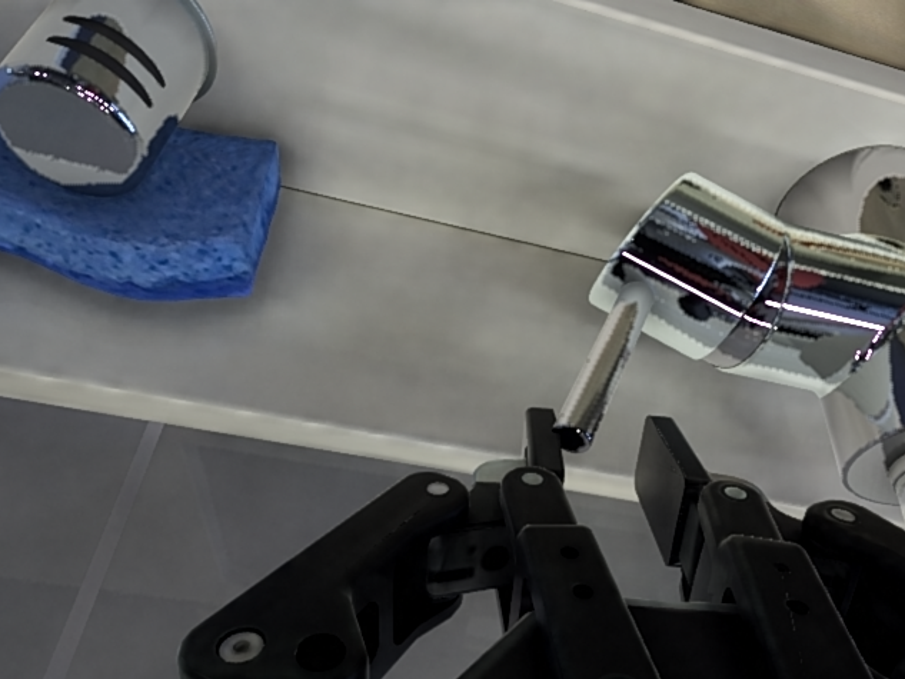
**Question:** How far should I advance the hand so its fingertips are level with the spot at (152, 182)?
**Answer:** 5.4cm or so.

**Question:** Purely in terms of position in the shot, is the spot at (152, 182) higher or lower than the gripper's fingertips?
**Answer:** In the shot, the spot at (152, 182) appears higher than the gripper's fingertips.

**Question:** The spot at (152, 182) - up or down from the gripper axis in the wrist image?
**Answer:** The answer is up.

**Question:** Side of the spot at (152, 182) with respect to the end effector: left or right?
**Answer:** The answer is left.

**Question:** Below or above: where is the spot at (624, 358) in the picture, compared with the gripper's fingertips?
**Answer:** The spot at (624, 358) appears above the gripper's fingertips in the picture.

